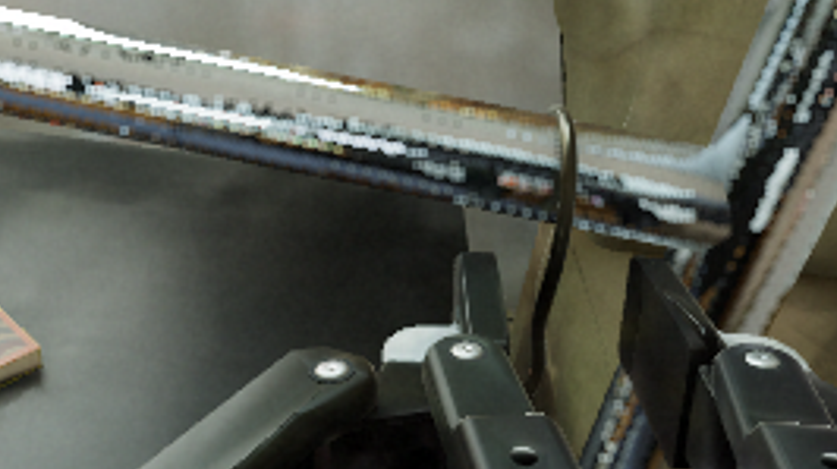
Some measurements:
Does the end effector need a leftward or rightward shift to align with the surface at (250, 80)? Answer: Confirmed: left.
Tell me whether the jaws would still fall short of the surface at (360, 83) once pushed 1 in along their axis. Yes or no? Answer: No
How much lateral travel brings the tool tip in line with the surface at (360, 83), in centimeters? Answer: About 3.7 cm to the left, I think.
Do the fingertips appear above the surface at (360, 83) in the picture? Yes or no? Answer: No.
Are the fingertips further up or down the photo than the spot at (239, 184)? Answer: In the photo, the fingertips appear further down.
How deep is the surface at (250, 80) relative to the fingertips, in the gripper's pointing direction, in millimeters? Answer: Around 9 mm to go.
